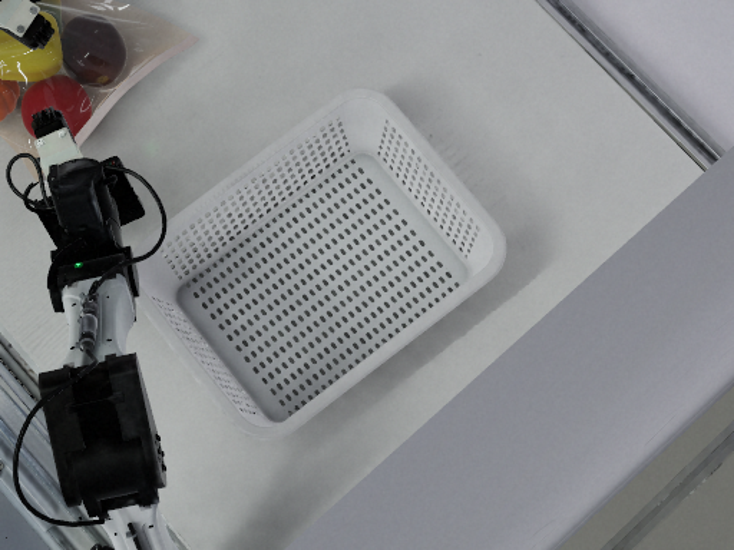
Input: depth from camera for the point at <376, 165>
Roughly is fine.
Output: Approximately 2.4 m
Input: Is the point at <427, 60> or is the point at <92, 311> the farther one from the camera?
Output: The point at <427, 60>
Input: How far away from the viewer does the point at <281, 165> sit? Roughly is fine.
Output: Approximately 2.4 m
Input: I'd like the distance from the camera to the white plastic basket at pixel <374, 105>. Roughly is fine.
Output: Approximately 2.4 m
